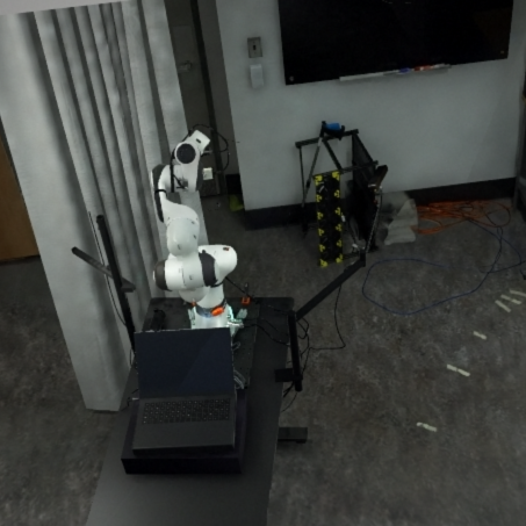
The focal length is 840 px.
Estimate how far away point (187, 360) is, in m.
2.936
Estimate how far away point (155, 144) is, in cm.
323.5
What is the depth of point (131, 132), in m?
3.285
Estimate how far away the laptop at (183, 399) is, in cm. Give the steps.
Actual size ≈ 42.0 cm
Endpoints: (180, 329), (186, 452)
Size in the image = √((186 − 180)² + (452 − 329)²) = 123 px
Distance from the camera = focal length × actual size ÷ size in the image = 840 × 42.0 ÷ 123 = 286.8 cm
